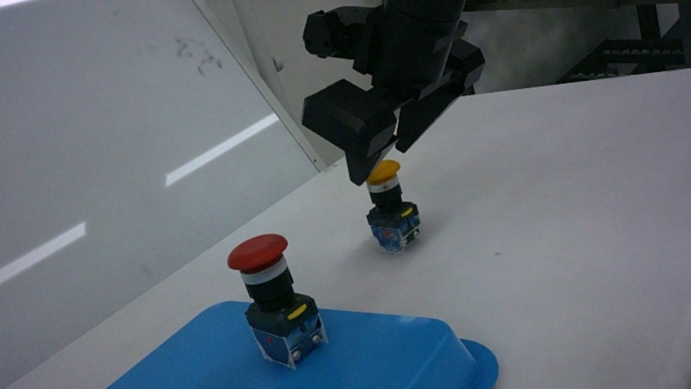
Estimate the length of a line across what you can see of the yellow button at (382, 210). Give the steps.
Physical size ≈ 4.1 cm
Opposite edges: (366, 216), (408, 201)
Size in pixels = sqrt((408 - 366)^2 + (216 - 201)^2) = 45 px
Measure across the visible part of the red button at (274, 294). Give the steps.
Physical size ≈ 8.1 cm
Opposite edges: (251, 238), (300, 357)
Size in pixels = sqrt((300 - 251)^2 + (357 - 238)^2) = 129 px
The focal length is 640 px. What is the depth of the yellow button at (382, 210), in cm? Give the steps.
Distance = focal length * physical size / size in pixels = 640 * 4.1 / 45 = 58.3 cm
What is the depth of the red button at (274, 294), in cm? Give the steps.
Distance = focal length * physical size / size in pixels = 640 * 8.1 / 129 = 40.2 cm
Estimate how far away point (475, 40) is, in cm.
201.5
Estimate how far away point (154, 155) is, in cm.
76.6
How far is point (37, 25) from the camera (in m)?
0.743
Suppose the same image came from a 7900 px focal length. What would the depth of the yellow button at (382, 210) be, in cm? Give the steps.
Distance = focal length * physical size / size in pixels = 7900 * 4.1 / 45 = 719.8 cm
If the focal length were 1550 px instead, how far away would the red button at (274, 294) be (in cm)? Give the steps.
Distance = focal length * physical size / size in pixels = 1550 * 8.1 / 129 = 97.3 cm
